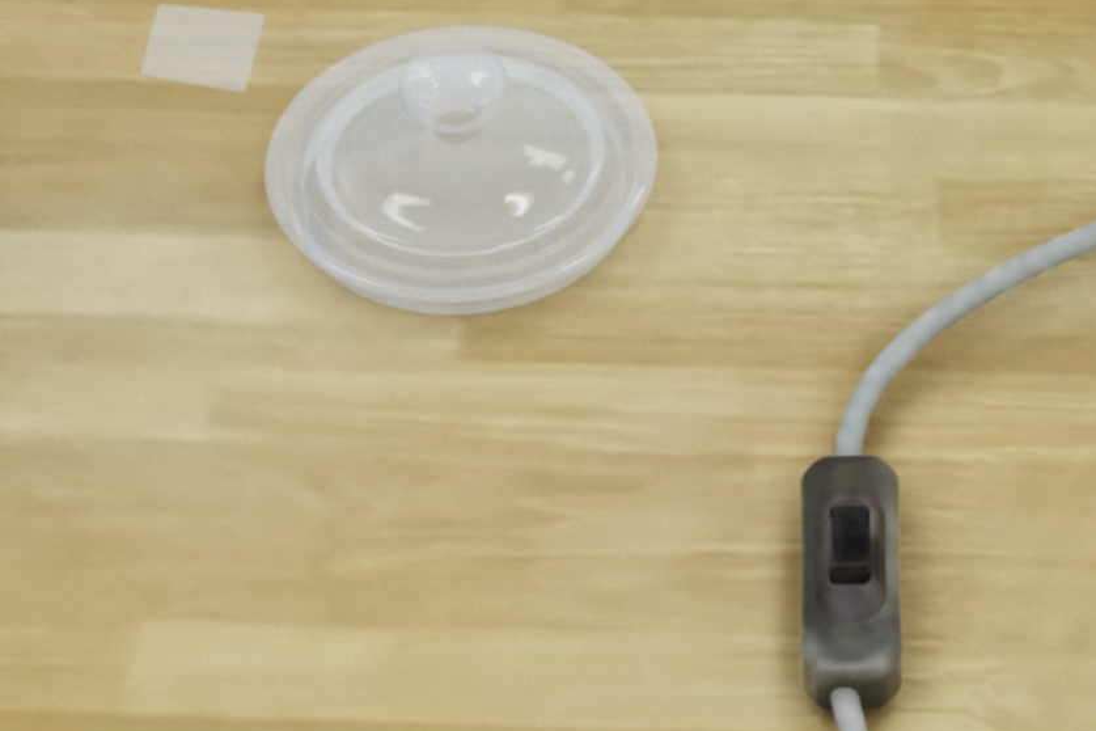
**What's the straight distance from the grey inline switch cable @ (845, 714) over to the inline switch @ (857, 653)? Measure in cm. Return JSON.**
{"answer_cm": 1.3}

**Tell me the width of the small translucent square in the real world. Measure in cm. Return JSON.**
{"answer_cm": 2.7}

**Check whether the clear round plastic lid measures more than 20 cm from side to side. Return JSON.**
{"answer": false}

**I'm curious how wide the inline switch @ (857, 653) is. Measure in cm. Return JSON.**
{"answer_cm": 2.1}

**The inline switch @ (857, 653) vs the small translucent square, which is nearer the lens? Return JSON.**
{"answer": "inline switch"}

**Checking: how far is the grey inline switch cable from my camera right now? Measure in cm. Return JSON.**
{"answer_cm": 86.6}

